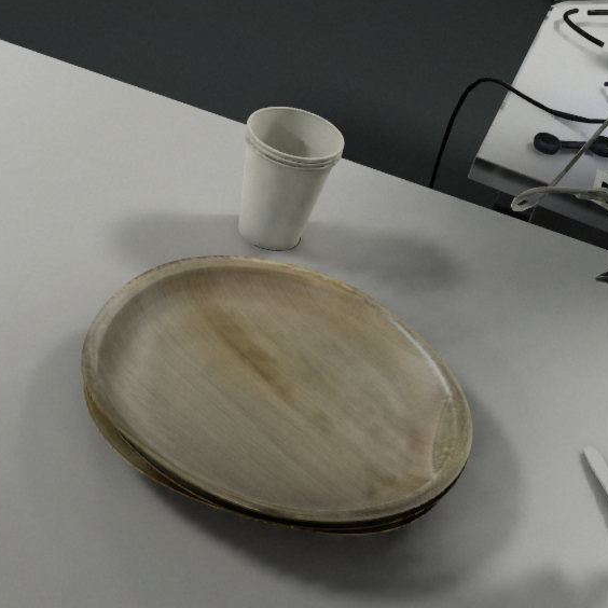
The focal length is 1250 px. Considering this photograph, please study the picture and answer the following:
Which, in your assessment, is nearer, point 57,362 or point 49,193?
point 57,362

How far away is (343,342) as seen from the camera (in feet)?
2.985

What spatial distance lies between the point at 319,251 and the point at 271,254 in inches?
1.73

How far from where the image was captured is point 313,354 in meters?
0.895

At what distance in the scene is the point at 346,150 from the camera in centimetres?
263.2

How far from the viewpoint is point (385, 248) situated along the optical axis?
1.055 m

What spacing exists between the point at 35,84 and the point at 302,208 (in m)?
0.312

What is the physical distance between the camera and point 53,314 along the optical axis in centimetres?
89.2

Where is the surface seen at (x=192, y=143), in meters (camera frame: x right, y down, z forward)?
(-0.100, -0.144, 1.114)

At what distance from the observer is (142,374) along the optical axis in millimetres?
834

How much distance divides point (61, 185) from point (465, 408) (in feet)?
1.268

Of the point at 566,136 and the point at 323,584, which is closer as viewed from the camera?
the point at 323,584

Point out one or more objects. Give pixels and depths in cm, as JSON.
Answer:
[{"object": "white cup", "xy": [279, 176], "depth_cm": 96.0}, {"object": "light brown plate", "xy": [288, 401], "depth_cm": 85.1}]

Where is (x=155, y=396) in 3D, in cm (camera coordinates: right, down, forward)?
(-9.8, 6.1, 82.1)

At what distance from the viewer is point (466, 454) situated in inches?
32.36

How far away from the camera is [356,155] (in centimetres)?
262.4

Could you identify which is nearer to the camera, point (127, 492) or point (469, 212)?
point (127, 492)

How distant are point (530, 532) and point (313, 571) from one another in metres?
0.161
